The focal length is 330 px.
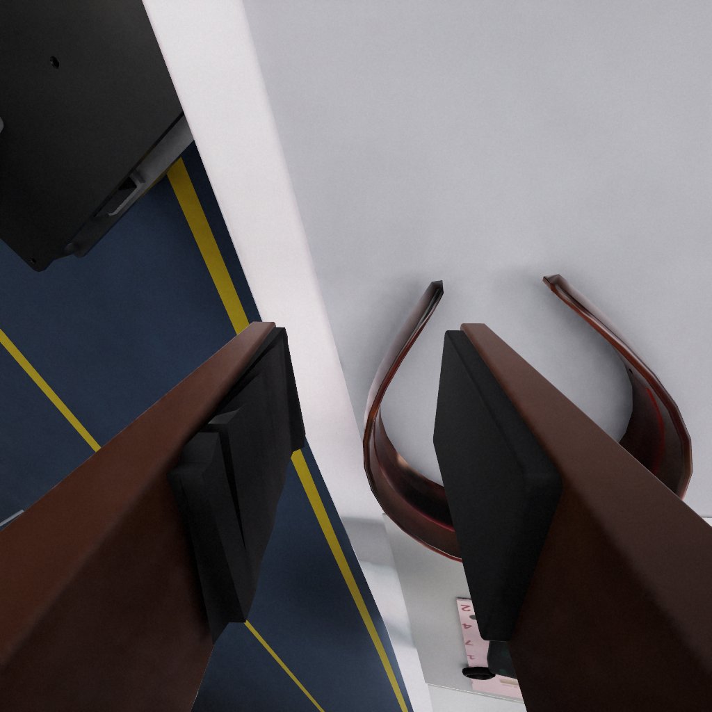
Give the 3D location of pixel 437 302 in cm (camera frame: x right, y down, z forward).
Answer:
(3.0, -2.0, 12.2)

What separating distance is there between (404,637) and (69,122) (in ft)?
2.629

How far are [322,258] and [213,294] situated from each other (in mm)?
1003

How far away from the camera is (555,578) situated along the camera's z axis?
0.094 ft

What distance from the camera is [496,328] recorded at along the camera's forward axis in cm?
15.0

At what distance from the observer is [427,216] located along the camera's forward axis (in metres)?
0.130

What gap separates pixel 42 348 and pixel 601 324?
1.807 meters

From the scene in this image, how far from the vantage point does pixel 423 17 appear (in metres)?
0.100

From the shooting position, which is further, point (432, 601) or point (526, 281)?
point (432, 601)

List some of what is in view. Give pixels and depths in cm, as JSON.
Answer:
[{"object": "headband", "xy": [411, 510], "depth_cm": 18.4}]

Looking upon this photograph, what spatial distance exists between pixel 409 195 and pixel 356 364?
0.275 feet

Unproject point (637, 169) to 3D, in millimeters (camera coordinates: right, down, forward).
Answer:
(93, -62, 110)

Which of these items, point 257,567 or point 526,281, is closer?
point 257,567

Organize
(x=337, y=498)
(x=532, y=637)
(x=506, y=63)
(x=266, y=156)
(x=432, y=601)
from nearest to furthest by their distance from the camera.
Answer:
(x=532, y=637), (x=506, y=63), (x=266, y=156), (x=337, y=498), (x=432, y=601)

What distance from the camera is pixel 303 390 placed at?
194 mm

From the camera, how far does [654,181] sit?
0.365ft

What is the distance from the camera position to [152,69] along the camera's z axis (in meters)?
0.423

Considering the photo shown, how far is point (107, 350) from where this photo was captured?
1266mm
